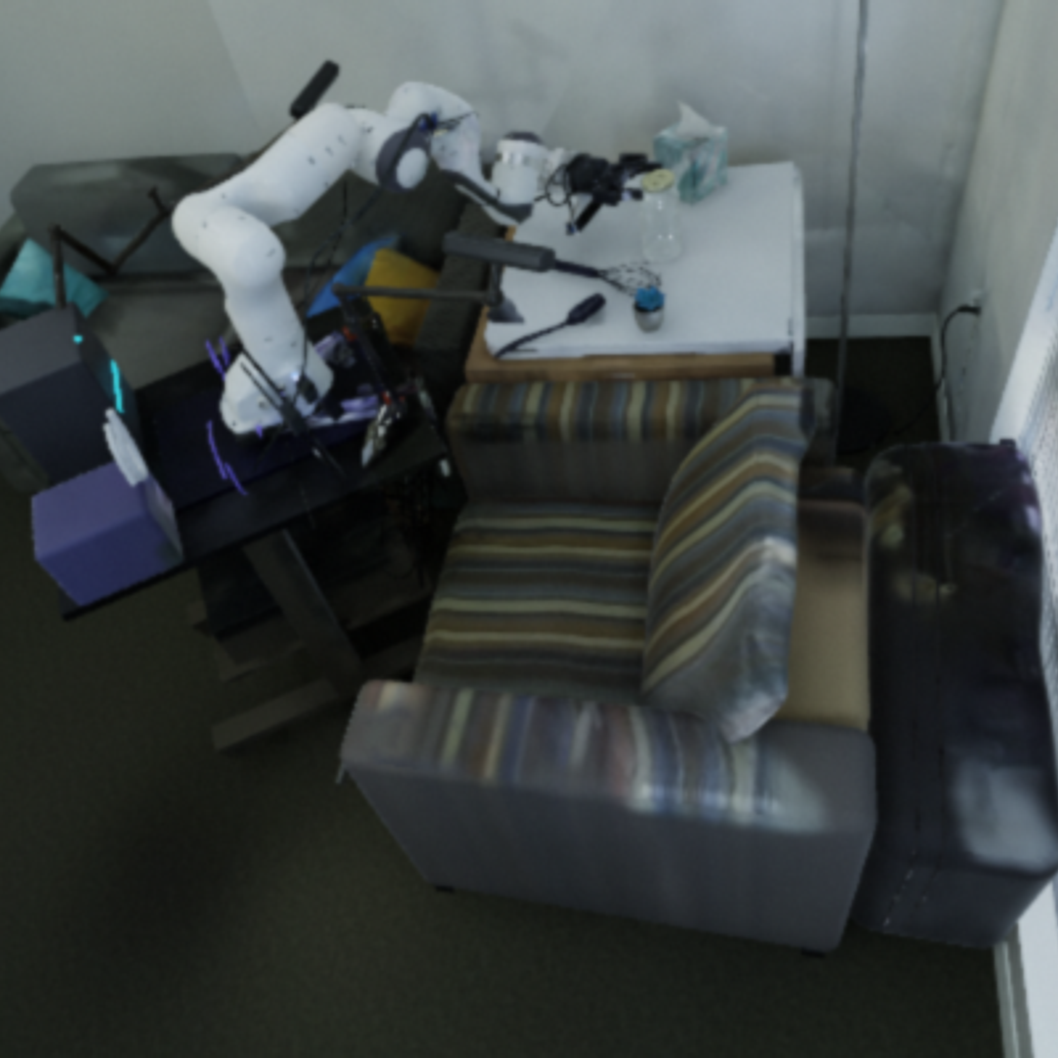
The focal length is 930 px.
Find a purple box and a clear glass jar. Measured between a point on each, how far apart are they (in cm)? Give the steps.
Purple box: at (93, 522), depth ≈ 154.5 cm
Clear glass jar: at (667, 215), depth ≈ 188.8 cm
Gap across the image ≈ 120.4 cm
Depth gap = 188.8 - 154.5 = 34.3 cm
Distance = sqrt(gap across the image^2 + depth gap^2) = sqrt(120.4^2 + 34.3^2) = 125.2 cm
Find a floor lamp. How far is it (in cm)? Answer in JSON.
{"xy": [863, 406], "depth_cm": 246.0}
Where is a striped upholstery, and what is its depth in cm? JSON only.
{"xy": [699, 641], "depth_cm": 141.8}
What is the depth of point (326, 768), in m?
2.18
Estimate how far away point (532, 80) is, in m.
2.29
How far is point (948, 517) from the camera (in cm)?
167.4
